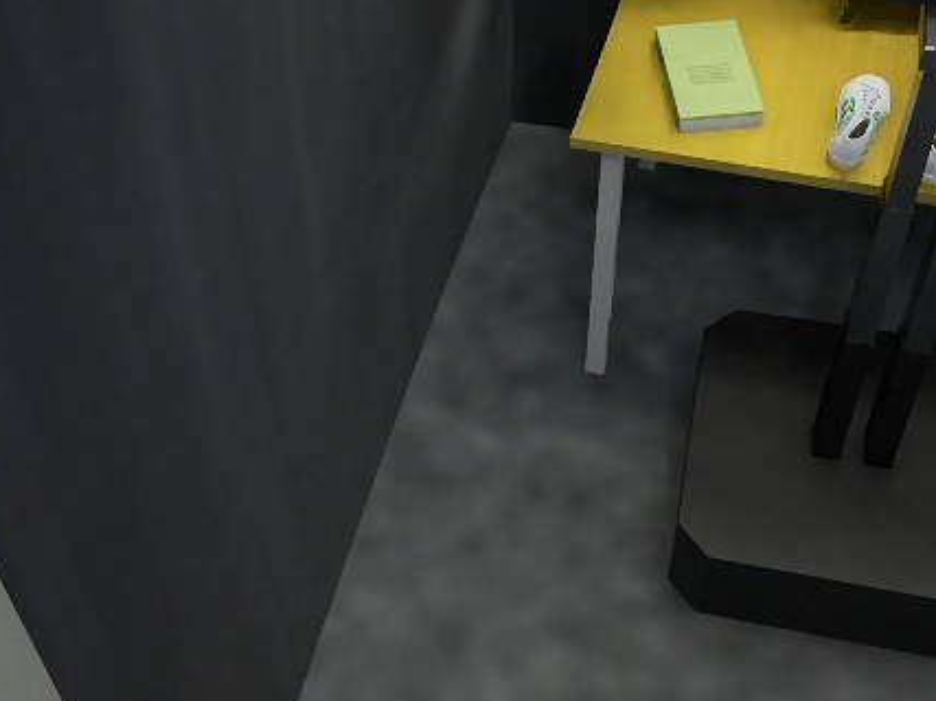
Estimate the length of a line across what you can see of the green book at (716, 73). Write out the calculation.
Actual size ≈ 16.6 cm
Edge pixels: (666, 87), (749, 65)
Apparent size = √((749 − 666)² + (87 − 65)²) = 86 px
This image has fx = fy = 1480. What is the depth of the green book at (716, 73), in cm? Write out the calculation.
Distance from the camera = focal length × actual size ÷ apparent size = 1480 × 16.6 ÷ 86 = 285.7 cm
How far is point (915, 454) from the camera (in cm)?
282.1
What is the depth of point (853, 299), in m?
2.55
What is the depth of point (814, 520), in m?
2.75
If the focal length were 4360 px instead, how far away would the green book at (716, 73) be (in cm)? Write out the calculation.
Distance from the camera = focal length × actual size ÷ apparent size = 4360 × 16.6 ÷ 86 = 841.6 cm
